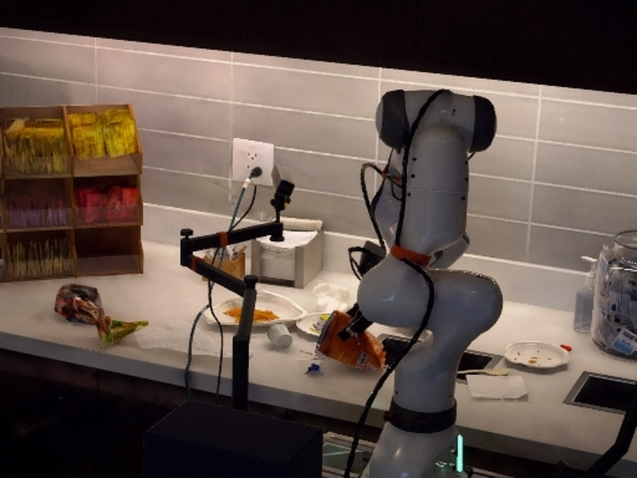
How far into the scene is the white plate @ 554,352, counting from the camera? Answer: 3.25 meters
Range to the red sachets @ 125,192? Answer: 3.60 meters
I'd like the distance from the camera to the spot at pixel 493,260. Answer: 3.57 meters
please estimate depth for the small cup @ 281,341 Answer: 3.23 meters
what's the real distance the red sachets @ 125,192 to the small cup @ 281,341 Answer: 0.65 meters
